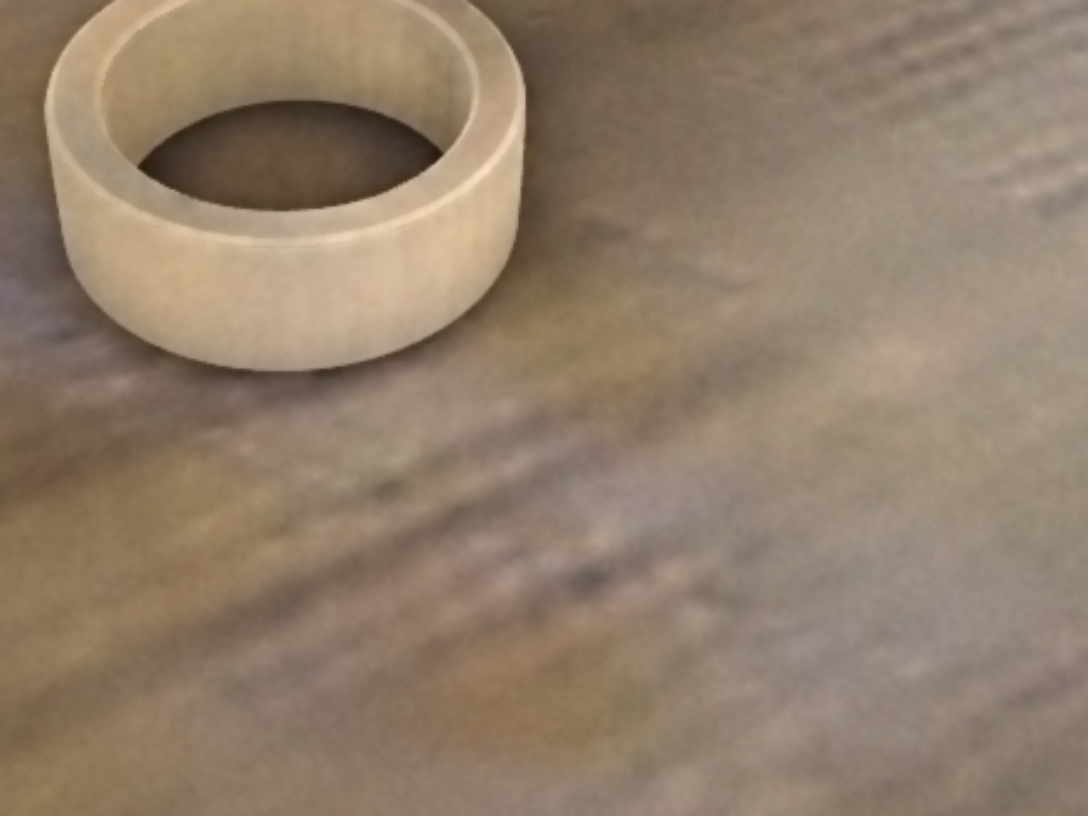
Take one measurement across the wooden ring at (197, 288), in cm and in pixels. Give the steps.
Physical span ~ 3.9 cm
Edge pixels: (51, 162), (522, 162)
Span in the image = 522 - 51 = 471 px
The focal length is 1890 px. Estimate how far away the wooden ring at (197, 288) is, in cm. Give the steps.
Depth = focal length * physical span / span in the image = 1890 * 3.9 / 471 = 15.6 cm
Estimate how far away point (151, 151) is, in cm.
17.9
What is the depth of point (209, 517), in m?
0.15
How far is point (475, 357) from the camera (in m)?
0.16
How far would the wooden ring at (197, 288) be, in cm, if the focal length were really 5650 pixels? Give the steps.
Depth = focal length * physical span / span in the image = 5650 * 3.9 / 471 = 46.8 cm
